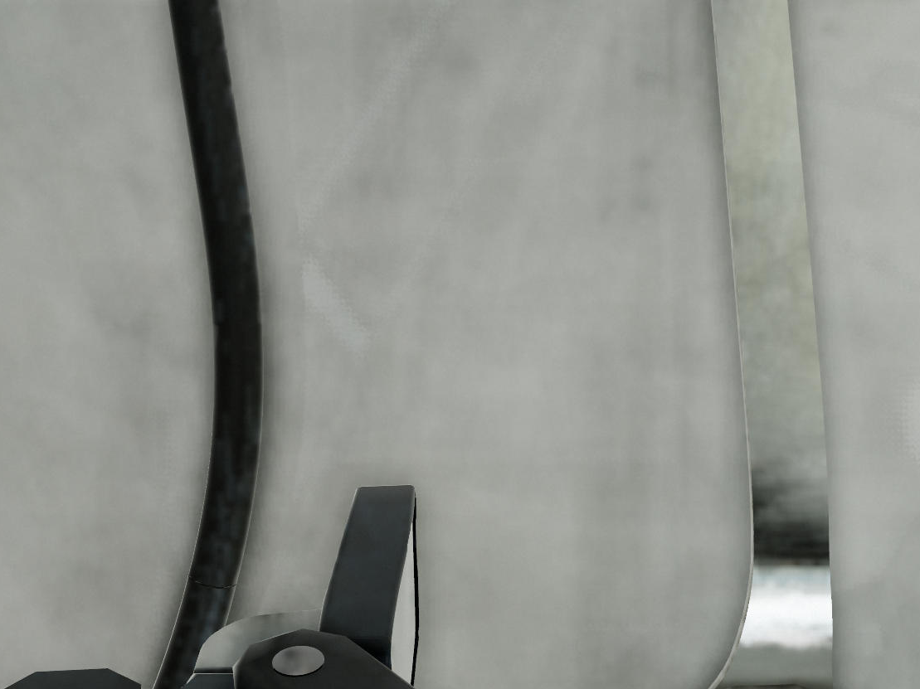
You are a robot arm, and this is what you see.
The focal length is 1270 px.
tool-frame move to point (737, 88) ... 0.1 centimetres to the left, 5.3 centimetres up, 1.8 centimetres forward
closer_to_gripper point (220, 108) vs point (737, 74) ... Point (737, 74)
